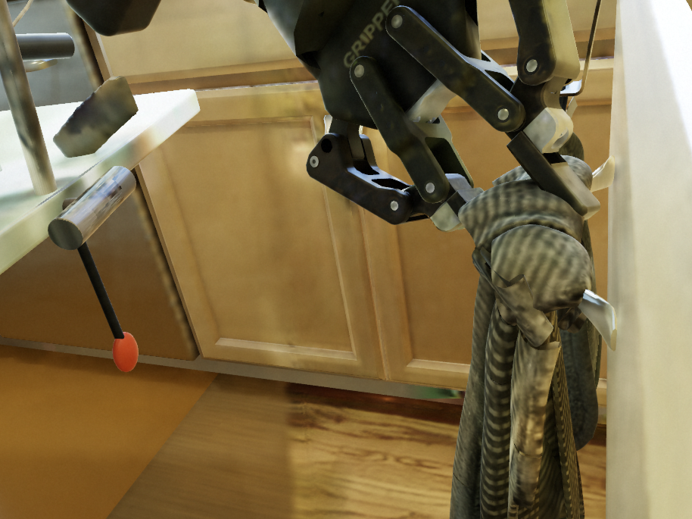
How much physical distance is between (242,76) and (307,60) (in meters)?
0.74

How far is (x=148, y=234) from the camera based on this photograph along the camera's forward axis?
47.35 inches

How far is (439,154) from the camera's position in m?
0.27

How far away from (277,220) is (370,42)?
2.737ft

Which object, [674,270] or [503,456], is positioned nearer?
[674,270]

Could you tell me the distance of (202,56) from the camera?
959 millimetres

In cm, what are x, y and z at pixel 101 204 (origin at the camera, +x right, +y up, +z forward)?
(-15.7, 3.6, 39.7)

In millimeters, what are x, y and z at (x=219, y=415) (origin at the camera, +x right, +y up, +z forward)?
(-282, -347, 1367)

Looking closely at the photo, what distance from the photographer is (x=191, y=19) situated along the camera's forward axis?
3.061 ft

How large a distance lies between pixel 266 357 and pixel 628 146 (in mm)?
1152

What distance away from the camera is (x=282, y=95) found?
37.09 inches

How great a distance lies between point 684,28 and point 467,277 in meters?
0.84

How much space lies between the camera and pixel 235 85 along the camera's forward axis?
0.99m

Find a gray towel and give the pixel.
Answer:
(529, 257)

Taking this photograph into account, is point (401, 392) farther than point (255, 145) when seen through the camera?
Yes

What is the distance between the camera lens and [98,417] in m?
1.42

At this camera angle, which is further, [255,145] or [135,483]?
[135,483]

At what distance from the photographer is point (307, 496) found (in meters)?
1.14
